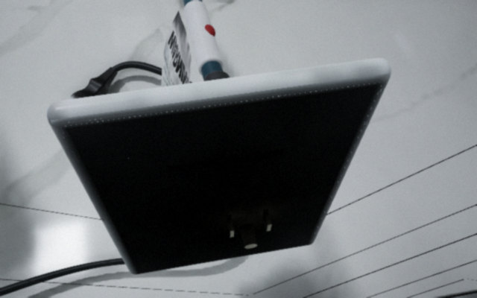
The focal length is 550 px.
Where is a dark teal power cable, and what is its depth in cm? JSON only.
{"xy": [206, 34], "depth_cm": 22.8}
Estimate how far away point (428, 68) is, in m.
0.500
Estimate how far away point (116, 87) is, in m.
0.481
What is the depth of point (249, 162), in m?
0.147
